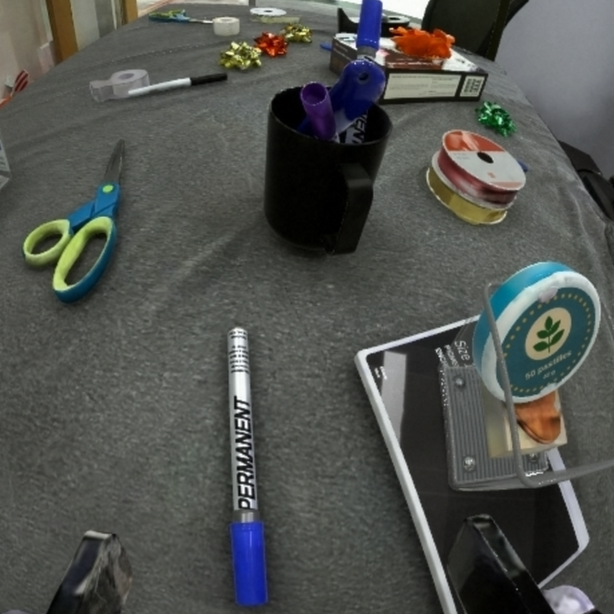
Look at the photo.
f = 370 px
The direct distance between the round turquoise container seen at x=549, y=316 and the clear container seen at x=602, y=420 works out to 3.3 inches.
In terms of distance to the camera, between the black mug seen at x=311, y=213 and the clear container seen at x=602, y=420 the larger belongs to the black mug.
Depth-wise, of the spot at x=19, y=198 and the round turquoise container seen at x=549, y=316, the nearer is the round turquoise container seen at x=549, y=316.
